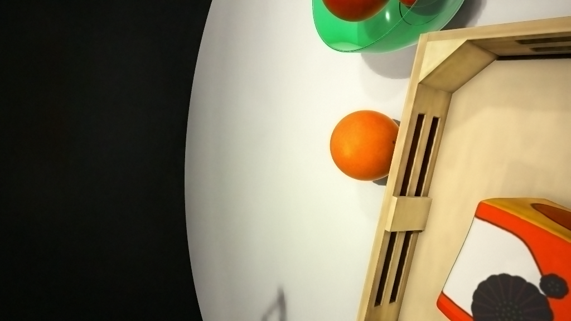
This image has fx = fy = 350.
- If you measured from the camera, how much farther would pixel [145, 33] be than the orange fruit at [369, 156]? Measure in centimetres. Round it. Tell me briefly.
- Looks like 70 centimetres.
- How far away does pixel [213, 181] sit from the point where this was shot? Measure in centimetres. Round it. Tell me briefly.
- The depth is 77 centimetres.
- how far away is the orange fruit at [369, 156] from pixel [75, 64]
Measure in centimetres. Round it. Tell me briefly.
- Around 92 centimetres, point to point.
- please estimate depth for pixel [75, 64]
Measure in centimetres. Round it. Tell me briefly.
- Depth: 92 centimetres.
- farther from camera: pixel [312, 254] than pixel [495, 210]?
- yes
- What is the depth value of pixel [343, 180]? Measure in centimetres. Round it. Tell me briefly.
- Roughly 42 centimetres.
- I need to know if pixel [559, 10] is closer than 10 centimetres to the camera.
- no
